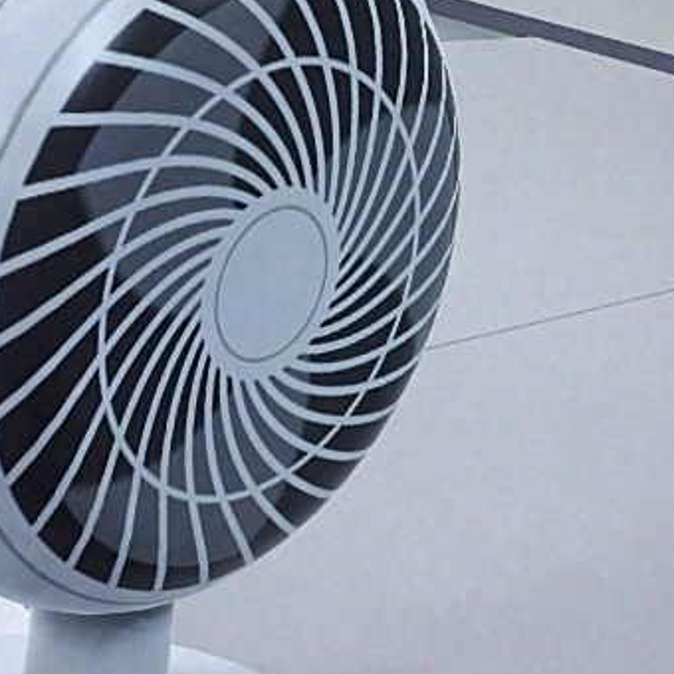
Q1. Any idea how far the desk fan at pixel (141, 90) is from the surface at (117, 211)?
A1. 2.6 cm

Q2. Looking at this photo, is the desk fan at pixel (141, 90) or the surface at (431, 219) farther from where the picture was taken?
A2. the surface at (431, 219)

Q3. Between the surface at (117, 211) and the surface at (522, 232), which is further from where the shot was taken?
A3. the surface at (522, 232)

